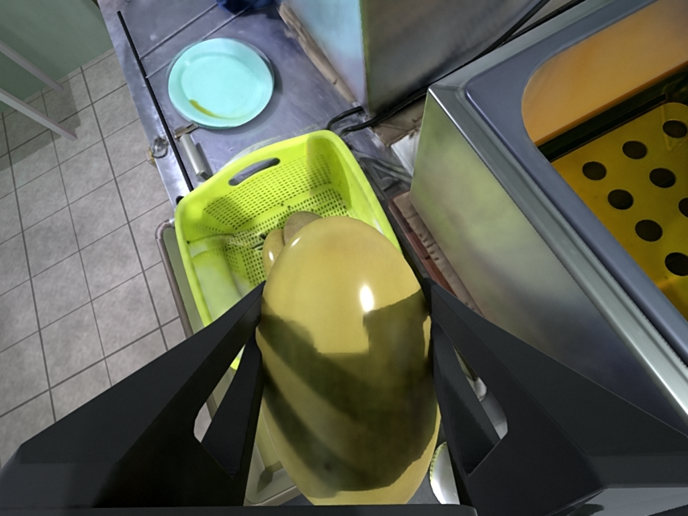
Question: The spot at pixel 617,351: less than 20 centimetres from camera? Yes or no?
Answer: yes

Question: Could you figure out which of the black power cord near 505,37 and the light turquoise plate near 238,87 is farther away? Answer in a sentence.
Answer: The light turquoise plate is deeper.

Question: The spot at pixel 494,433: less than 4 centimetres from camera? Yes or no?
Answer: no

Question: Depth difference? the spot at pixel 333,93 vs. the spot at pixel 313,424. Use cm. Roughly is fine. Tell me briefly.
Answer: Looks like 42 centimetres.

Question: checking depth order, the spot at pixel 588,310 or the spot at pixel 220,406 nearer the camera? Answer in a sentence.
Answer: The nearer one is the spot at pixel 220,406.

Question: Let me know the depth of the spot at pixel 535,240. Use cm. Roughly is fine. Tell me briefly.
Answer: 15 centimetres, roughly.

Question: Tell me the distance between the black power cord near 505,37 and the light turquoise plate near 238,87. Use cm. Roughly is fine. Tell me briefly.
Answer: 47 centimetres or so.

